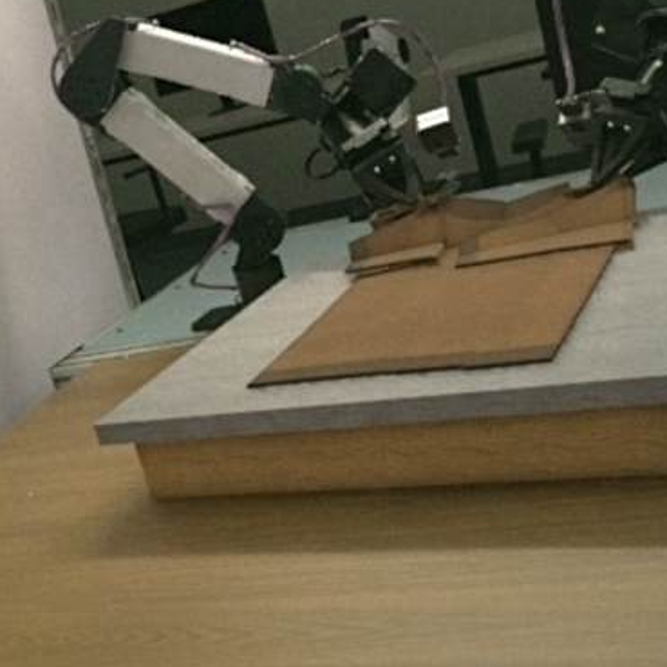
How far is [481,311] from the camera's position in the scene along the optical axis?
3.322ft

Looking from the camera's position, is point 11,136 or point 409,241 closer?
point 409,241

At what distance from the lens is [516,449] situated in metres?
0.882

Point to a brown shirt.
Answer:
(447,252)

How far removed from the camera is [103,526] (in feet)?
3.332

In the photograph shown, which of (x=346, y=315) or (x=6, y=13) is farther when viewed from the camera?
(x=6, y=13)

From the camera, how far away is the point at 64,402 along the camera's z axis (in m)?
1.405

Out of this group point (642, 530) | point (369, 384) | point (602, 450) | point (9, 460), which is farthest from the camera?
point (9, 460)

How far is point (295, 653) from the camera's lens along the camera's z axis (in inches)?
29.44

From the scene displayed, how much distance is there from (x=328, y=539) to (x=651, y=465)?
0.777ft

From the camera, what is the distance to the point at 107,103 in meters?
1.368

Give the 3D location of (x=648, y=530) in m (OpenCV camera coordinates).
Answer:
(0.201, 0.126, 0.778)

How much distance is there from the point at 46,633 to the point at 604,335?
46.4 centimetres

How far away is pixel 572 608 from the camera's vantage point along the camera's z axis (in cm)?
71.7

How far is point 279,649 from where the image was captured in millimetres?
757

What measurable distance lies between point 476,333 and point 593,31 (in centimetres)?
47.1

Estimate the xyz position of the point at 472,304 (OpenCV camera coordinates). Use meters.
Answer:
(0.121, -0.026, 1.039)

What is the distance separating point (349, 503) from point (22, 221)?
2.656 ft
